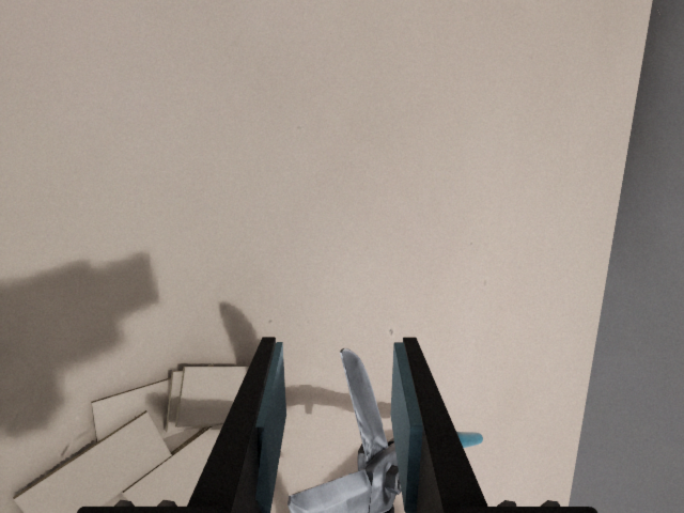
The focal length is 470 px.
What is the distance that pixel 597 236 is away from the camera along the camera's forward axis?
0.638 meters

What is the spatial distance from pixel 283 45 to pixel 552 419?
547 millimetres

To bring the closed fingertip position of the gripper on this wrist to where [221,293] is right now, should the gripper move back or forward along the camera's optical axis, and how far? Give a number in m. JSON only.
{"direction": "forward", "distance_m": 0.155}

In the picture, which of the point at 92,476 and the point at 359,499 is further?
the point at 92,476

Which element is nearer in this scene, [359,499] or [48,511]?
[359,499]

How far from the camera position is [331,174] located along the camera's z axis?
355 mm

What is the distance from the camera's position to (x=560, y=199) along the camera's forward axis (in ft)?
1.869

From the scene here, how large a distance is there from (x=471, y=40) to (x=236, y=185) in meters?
0.285

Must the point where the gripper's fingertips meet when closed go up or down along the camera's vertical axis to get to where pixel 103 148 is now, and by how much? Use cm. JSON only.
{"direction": "up", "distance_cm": 9.9}

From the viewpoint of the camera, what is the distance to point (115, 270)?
0.264 meters

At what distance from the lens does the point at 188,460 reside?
0.296 m

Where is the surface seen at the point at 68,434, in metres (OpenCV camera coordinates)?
(-0.149, 0.097, 0.256)

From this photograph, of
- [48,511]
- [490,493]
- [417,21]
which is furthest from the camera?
[490,493]

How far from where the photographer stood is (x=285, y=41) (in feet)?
1.053

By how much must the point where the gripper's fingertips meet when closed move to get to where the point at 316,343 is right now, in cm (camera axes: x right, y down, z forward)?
(-1.8, 2.7, 20.8)

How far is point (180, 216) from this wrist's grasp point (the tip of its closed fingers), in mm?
177

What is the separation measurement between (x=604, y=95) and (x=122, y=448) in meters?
0.670

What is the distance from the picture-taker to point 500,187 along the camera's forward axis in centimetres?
49.2

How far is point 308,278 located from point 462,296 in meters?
0.188

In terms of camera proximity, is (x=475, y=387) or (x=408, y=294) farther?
(x=475, y=387)

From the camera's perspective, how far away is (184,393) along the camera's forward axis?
28.5 centimetres

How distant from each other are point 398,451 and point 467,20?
424mm

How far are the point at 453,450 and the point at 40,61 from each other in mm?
259

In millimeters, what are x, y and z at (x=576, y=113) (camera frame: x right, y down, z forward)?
(290, -176, 577)

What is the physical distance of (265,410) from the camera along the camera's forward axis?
0.380ft

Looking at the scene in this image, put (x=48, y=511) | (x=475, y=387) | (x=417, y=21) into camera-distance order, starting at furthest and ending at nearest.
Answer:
1. (x=475, y=387)
2. (x=417, y=21)
3. (x=48, y=511)

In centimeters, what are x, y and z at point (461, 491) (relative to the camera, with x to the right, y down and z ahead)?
(2.3, 4.6, 9.2)
